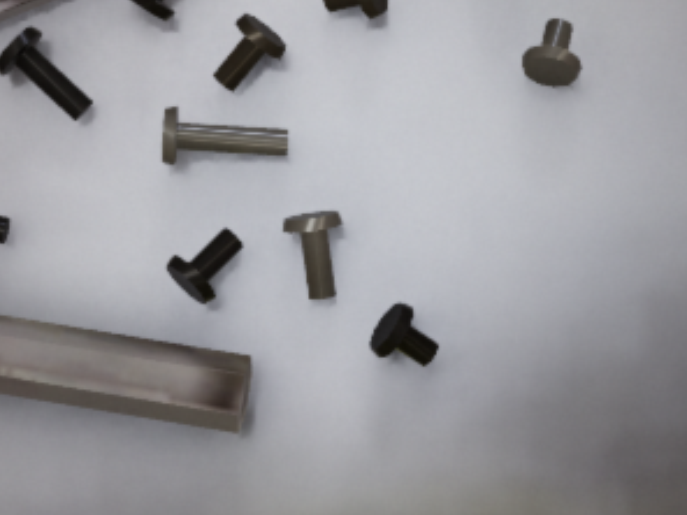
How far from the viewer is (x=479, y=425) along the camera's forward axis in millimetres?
113

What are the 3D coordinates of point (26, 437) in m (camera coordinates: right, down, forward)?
(-0.023, 0.013, 0.115)

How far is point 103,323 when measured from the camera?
116 mm

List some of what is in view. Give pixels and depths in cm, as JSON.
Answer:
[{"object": "loose screw", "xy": [398, 332], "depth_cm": 11.0}]

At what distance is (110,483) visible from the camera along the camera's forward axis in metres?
0.12

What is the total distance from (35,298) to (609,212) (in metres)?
0.04

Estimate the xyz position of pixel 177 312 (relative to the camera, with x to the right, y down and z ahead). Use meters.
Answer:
(-0.012, 0.004, 0.115)

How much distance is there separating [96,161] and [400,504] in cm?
3.4

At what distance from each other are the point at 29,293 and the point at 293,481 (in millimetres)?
24

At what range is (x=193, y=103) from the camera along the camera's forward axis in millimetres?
116

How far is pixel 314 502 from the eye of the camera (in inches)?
4.47

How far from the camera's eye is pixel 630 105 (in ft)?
0.38

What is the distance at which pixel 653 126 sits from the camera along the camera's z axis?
0.374 ft

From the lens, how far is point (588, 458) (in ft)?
0.37
